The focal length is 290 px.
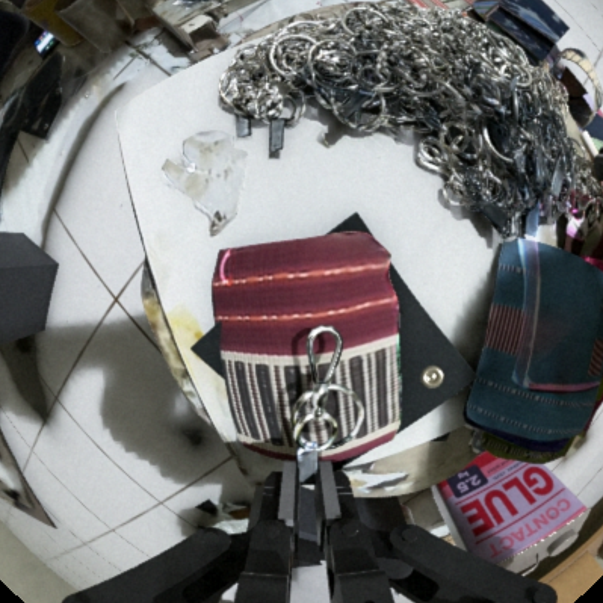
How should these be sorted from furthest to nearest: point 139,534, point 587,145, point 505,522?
point 139,534, point 505,522, point 587,145

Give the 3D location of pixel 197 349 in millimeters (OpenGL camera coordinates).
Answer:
(-57, -27, -152)

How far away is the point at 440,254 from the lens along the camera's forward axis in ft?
0.51

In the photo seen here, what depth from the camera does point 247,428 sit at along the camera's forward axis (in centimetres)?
15.6

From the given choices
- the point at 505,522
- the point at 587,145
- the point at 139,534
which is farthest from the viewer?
the point at 139,534

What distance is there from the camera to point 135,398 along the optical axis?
0.41 m

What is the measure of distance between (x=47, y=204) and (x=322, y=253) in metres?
0.54

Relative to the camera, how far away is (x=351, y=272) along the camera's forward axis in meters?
0.14

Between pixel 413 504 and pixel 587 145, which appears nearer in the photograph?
pixel 587 145

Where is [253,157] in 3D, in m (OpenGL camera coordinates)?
(-0.027, 0.080, -0.147)

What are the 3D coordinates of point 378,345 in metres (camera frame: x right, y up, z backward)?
(0.039, -0.022, -0.143)

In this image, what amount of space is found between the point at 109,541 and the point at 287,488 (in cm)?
95.6

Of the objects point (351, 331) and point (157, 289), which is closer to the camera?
point (351, 331)

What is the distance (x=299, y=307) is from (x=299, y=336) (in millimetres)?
13

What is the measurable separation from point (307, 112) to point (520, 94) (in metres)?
0.12

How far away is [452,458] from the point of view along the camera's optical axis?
0.18 metres

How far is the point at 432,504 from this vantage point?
43.7cm

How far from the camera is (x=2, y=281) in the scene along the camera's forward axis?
261mm

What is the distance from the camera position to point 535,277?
13.3 centimetres

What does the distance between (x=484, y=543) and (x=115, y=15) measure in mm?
960

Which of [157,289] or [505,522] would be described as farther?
[505,522]

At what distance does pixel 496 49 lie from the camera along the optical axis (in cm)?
8.7

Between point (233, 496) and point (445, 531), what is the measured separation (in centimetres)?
46.8
